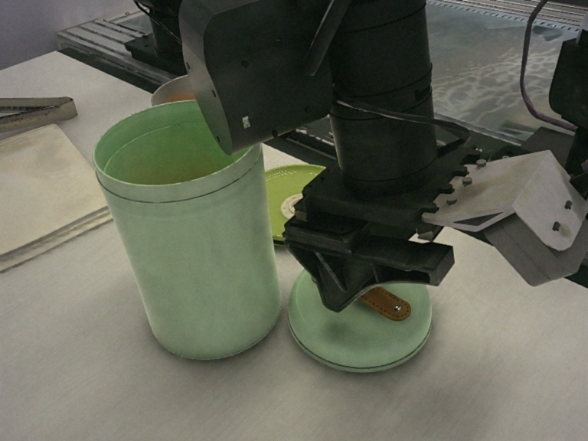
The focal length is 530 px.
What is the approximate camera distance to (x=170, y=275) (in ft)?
1.101

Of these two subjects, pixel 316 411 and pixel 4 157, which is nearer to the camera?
pixel 316 411

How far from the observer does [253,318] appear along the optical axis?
38.2 centimetres

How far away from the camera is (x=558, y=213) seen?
25.3 centimetres

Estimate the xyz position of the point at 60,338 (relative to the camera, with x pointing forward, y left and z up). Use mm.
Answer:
(415, 183, -92)

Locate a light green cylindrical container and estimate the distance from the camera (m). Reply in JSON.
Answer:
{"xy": [172, 224], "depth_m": 0.307}

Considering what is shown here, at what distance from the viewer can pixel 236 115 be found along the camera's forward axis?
231mm

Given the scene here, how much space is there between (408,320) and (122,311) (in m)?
0.229

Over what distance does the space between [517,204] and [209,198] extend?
6.39 inches

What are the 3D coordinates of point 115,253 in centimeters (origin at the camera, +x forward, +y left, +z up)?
(48.9, 16.5, -3.0)

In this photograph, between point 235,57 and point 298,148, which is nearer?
point 235,57

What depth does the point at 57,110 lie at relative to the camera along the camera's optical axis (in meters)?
0.686

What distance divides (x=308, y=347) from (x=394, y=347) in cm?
6.1

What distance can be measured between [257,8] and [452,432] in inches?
10.85

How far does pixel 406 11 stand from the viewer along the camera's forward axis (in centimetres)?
24.4

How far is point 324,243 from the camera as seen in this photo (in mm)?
307

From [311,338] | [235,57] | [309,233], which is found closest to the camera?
[235,57]

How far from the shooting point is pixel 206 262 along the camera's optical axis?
12.99 inches
